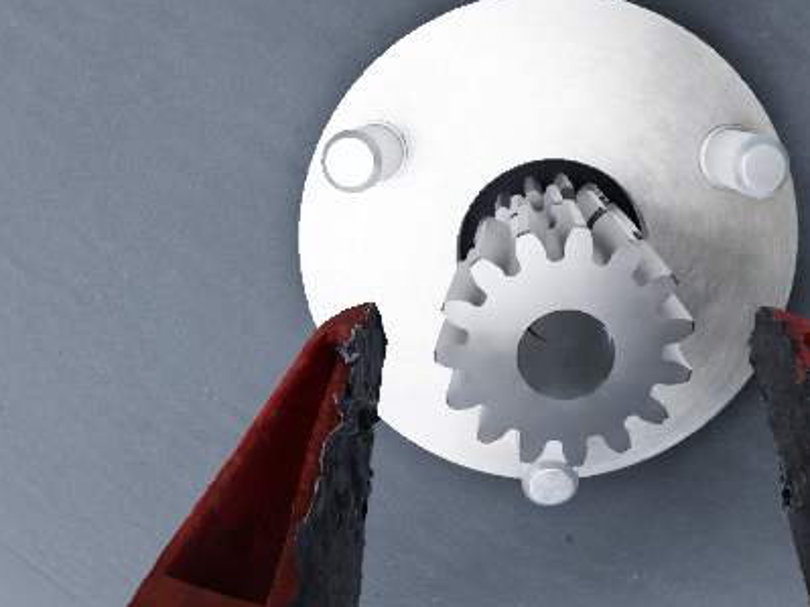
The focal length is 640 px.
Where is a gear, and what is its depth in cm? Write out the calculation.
Pixel: (482, 350)
Edge pixels: (477, 242), (627, 418)
Size in the image = √((627 − 477)² + (418 − 242)²) = 231 px
True size ≈ 3.9 cm
Distance = focal length × true size / size in the image = 640 × 3.9 / 231 = 10.8 cm
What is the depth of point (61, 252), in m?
0.185
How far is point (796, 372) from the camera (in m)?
0.081
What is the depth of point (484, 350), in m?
0.101
